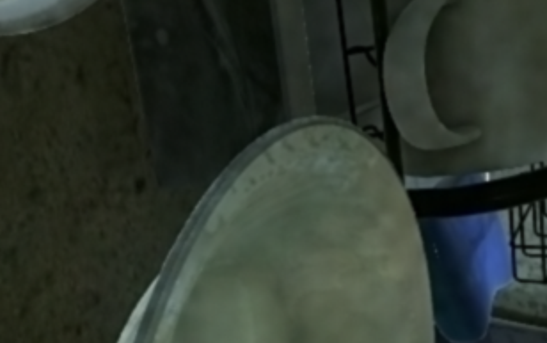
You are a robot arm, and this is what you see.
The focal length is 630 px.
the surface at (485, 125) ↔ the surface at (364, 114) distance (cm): 11.8
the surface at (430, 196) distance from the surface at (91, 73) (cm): 15.6
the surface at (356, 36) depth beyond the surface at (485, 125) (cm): 10.4
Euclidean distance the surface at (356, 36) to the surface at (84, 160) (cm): 20.9
